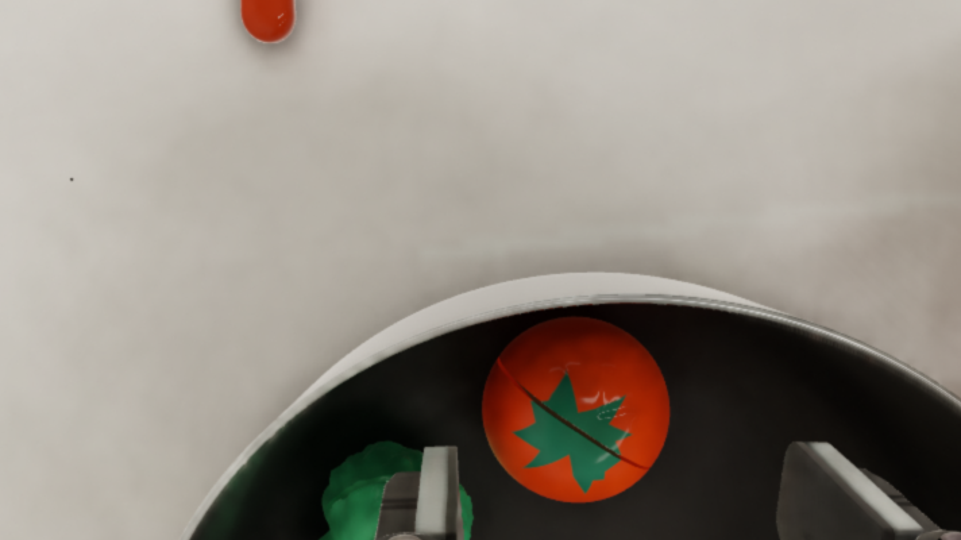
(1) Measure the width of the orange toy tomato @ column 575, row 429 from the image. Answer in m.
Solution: It measures about 0.057 metres.
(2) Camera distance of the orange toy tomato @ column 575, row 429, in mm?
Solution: I'd estimate 244 millimetres.
